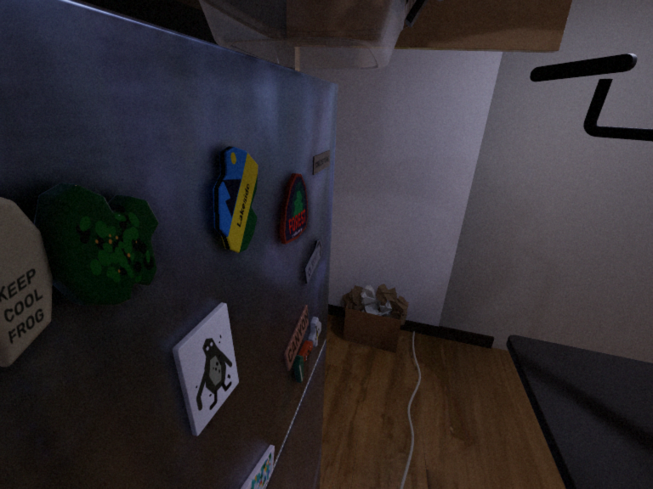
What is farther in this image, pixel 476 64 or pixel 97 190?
pixel 476 64

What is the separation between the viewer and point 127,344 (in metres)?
0.15

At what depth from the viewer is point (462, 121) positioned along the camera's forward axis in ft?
5.90

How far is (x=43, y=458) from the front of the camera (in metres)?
0.12

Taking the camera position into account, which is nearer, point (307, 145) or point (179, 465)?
point (179, 465)

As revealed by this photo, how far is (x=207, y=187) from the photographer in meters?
0.19

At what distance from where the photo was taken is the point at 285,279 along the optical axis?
0.35 meters

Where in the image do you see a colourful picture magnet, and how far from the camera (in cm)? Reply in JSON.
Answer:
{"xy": [264, 474], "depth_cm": 36.0}

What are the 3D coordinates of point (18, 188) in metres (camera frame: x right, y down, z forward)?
(-0.102, -0.019, 0.101)

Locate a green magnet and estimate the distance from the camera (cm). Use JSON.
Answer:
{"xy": [63, 244], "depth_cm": 10.5}

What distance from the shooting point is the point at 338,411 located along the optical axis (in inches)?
70.50

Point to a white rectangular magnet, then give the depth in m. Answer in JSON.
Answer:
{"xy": [211, 356], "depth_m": 0.217}

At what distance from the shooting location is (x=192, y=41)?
16.4 centimetres

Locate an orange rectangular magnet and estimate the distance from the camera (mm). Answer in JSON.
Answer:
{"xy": [299, 327], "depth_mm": 426}

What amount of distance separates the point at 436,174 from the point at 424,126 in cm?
30.4

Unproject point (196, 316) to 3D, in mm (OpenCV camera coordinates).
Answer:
(-87, 48, 203)

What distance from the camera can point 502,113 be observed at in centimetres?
173.6

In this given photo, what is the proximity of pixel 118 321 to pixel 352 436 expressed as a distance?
72.17 inches

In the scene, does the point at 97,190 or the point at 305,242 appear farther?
the point at 305,242

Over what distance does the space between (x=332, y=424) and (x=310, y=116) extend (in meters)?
1.79

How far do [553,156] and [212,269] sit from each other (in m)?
2.13
